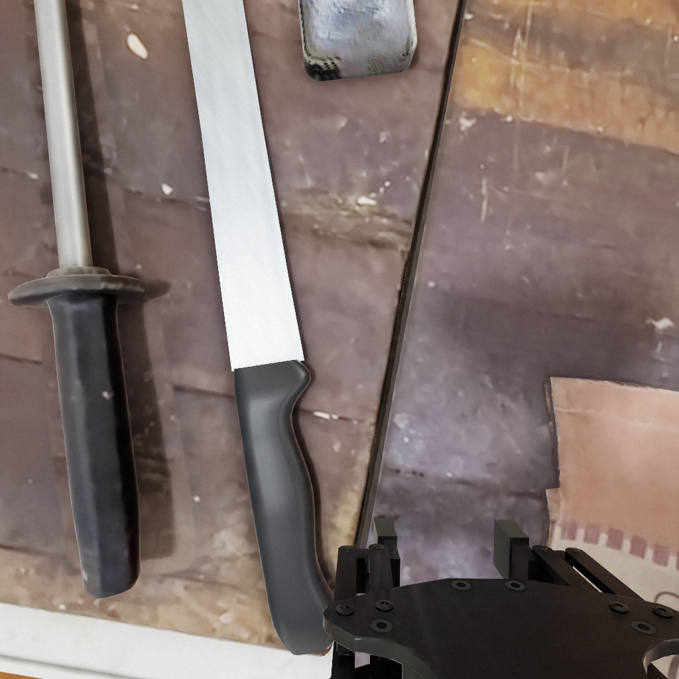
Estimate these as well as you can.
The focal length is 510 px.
Work out how far the silver bladed knife at [256, 354] is from the camera's viewpoint. Answer in inches. A rough figure will do.
=> 9 inches
Tell me the distance from the viewpoint to the spot at [13, 505]. Answer in inches. A rough figure will do.
=> 9 inches
Which is at less depth: the spot at [546, 130] or the honing steel at [95, 489]?
=> the honing steel at [95, 489]
Depth of the spot at [581, 226] from the viewer? Answer in inches. A rough figure will do.
=> 10 inches
Quick one: depth of the spot at [358, 176]? Answer in inches. A rough figure will do.
=> 9 inches
Say the depth of the spot at [50, 672]. Answer in inches. A rough figure will do.
=> 11 inches
